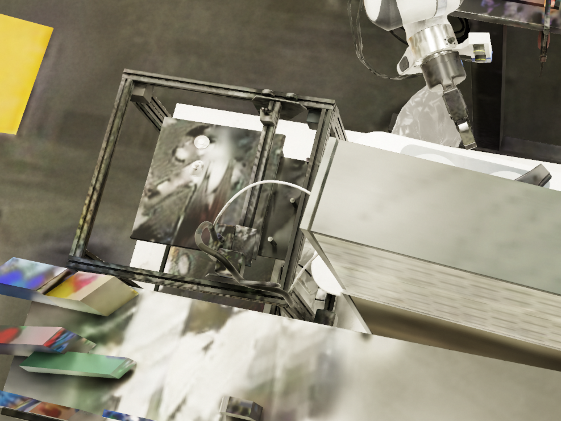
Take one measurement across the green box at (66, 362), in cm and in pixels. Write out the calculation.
True size ≈ 17.1 cm
Opposite edges: (25, 359), (130, 368)
Size in pixels = √((130 − 25)² + (368 − 359)²) = 105 px
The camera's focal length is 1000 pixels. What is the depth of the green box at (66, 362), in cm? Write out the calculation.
Depth = focal length × true size / size in pixels = 1000 × 17.1 / 105 = 162.9 cm
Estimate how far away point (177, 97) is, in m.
3.339
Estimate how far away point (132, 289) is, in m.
1.715
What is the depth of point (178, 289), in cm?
216.3
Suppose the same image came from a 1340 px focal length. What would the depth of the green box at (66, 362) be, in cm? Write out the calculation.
Depth = focal length × true size / size in pixels = 1340 × 17.1 / 105 = 218.2 cm
